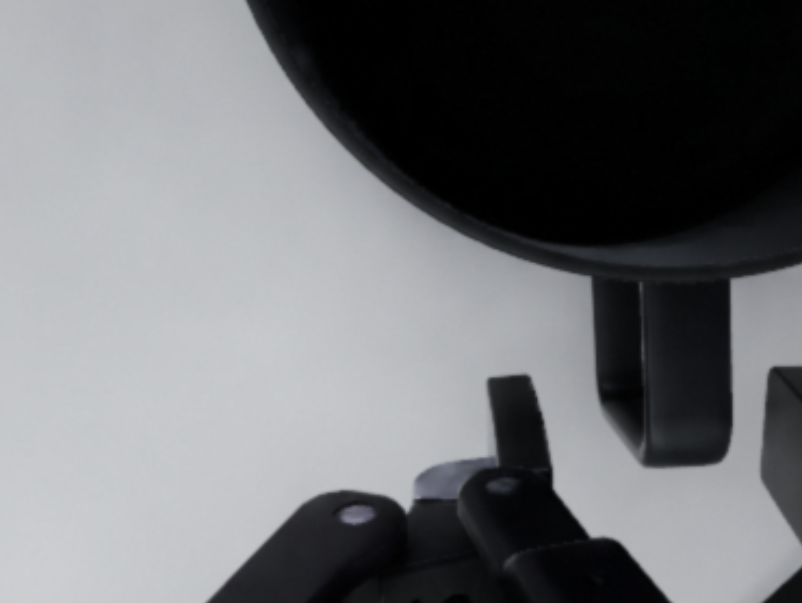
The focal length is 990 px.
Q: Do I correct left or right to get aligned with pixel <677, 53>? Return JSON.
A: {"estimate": "right"}
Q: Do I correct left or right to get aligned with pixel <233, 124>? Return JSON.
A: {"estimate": "left"}
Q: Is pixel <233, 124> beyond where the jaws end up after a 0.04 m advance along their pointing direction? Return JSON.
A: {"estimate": true}
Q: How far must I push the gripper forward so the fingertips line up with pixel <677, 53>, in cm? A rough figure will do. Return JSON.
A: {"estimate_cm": 7}
